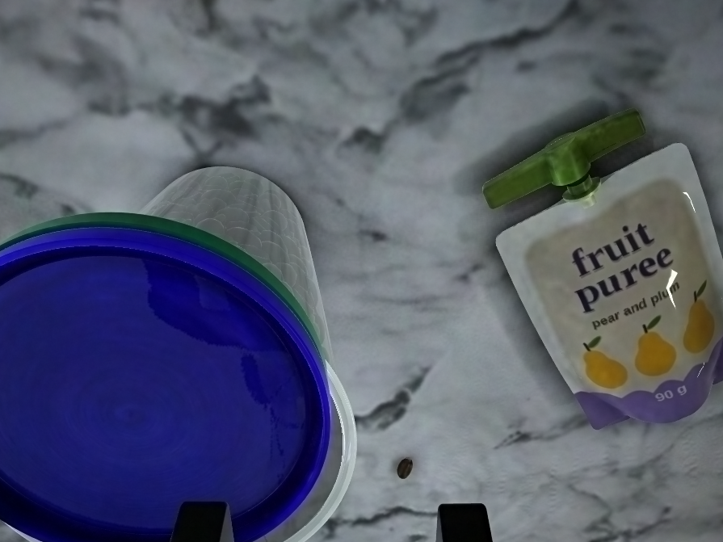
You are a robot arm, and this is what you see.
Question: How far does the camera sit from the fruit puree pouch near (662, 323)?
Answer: 26.9cm

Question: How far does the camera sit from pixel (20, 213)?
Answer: 27.1cm

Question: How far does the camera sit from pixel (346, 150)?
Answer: 26.3cm

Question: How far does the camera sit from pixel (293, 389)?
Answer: 15.0cm

